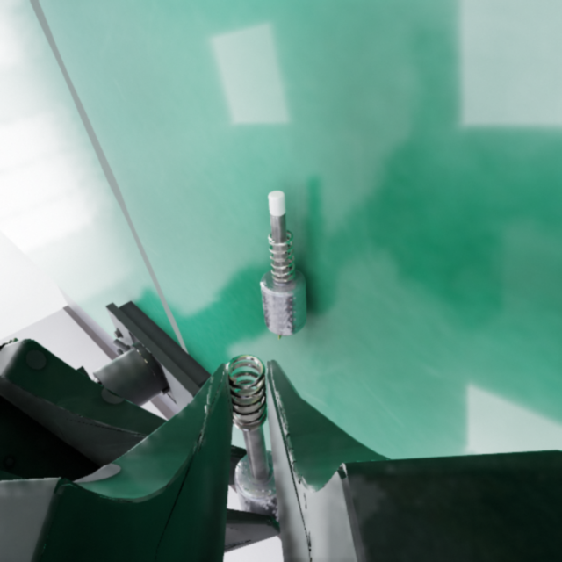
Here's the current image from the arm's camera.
Estimate depth: the grey metal cylinder at 280,304. Give it in centimeters. Answer: 23 cm.
Say the depth of the silver coil spring at 245,385. Give it in centimeters. Answer: 13 cm.
Is it the spot at pixel 248,25 or the spot at pixel 473,23 that's farther from the camera? Answer: The spot at pixel 248,25.
Looking at this photo, what's the depth of the spot at pixel 287,34 (centimeters)? Answer: 17 cm.
